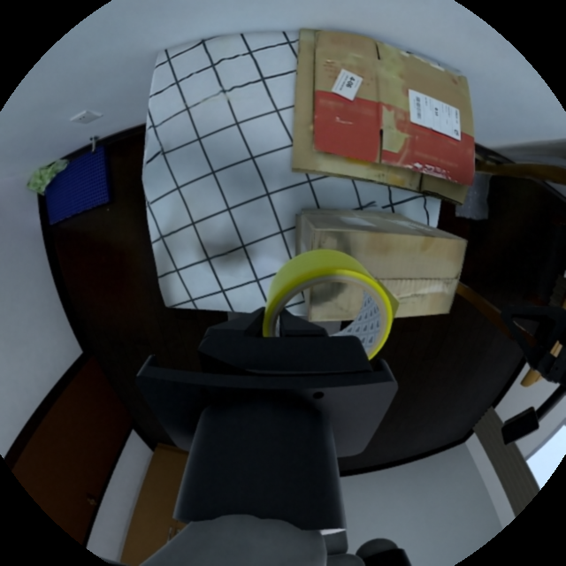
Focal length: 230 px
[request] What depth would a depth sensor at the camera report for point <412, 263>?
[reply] 23.1cm
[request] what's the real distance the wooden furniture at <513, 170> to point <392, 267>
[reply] 103.8cm
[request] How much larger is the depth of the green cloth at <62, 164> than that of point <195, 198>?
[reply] 30.4cm
